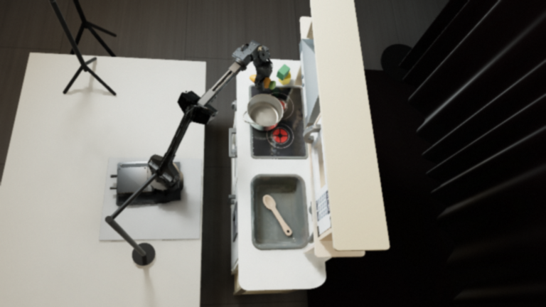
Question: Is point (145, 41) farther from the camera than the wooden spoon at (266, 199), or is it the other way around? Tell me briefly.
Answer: Point (145, 41), it's more distant.

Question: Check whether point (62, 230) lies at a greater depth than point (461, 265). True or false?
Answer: false

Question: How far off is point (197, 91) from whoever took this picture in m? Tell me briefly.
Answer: Estimated at 1.51m.

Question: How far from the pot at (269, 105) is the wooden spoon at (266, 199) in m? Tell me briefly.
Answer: Around 0.32m, point to point.

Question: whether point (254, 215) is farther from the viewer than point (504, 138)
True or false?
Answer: false

